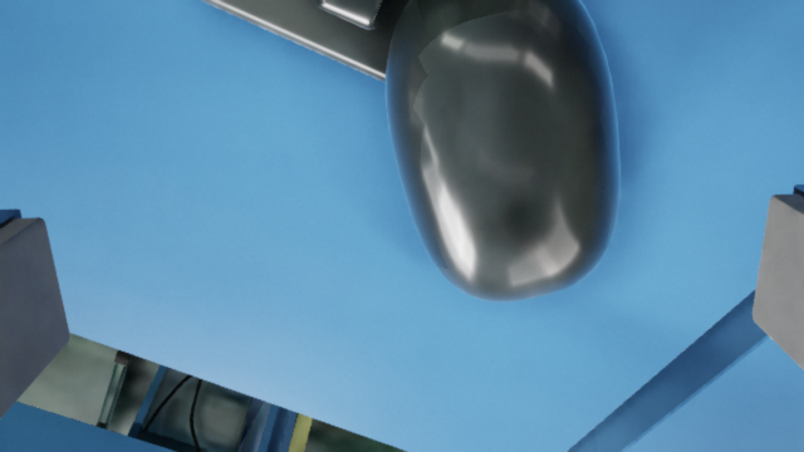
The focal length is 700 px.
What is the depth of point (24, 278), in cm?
8.2
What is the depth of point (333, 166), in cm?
22.4
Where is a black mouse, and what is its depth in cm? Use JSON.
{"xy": [535, 77], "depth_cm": 15.2}
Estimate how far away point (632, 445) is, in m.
0.298
